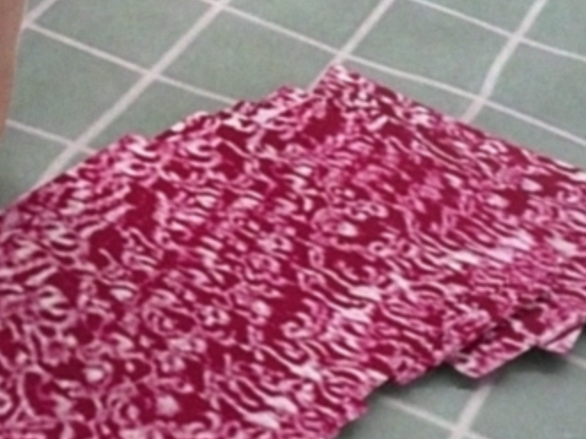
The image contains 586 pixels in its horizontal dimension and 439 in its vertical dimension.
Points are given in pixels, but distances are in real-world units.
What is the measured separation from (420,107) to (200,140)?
7.7 centimetres

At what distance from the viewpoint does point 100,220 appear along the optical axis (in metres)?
0.49

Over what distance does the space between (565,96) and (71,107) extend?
14.9 centimetres

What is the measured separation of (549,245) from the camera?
0.53 m

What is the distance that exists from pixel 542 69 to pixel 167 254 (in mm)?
174

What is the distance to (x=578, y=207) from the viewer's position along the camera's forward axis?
1.829 ft

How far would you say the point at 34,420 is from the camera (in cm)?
43.5

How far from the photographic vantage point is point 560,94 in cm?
61.1

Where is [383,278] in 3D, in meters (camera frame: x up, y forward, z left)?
(-0.014, 0.501, -0.021)

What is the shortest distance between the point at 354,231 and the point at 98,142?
71mm

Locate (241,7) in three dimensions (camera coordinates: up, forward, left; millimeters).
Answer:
(61, 612, 15)

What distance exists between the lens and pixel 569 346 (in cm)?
50.3

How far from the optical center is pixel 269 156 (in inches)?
20.88

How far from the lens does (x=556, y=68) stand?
62.5 cm

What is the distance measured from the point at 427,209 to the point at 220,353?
0.281 feet

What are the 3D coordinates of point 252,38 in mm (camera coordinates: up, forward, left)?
(51, 599, 11)

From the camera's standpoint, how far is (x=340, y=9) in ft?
2.05

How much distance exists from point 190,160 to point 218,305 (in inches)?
2.14
